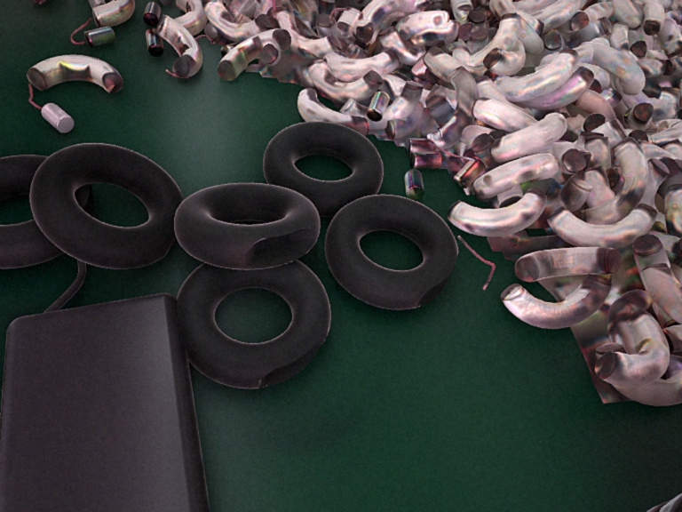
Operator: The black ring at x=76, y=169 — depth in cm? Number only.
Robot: 26.2
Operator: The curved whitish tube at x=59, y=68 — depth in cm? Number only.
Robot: 35.0
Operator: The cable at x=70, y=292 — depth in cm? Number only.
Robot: 25.1
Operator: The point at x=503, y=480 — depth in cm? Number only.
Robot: 23.4
